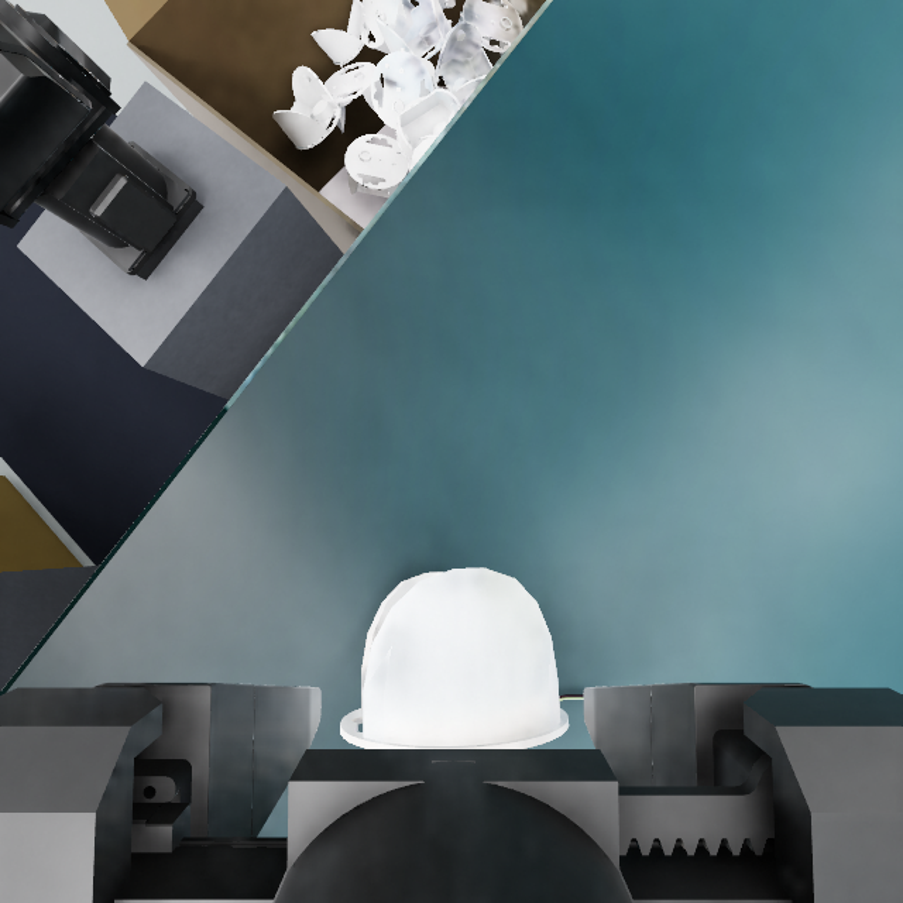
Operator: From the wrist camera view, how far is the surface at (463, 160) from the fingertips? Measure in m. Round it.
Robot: 0.28 m.
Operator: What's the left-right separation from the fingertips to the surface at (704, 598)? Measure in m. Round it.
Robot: 0.11 m right.
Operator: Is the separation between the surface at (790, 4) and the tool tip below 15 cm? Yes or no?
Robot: No.
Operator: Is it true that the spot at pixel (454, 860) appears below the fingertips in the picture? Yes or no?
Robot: Yes.
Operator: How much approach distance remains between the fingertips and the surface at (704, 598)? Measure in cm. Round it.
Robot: 7 cm.
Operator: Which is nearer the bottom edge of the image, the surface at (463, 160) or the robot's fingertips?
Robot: The robot's fingertips.
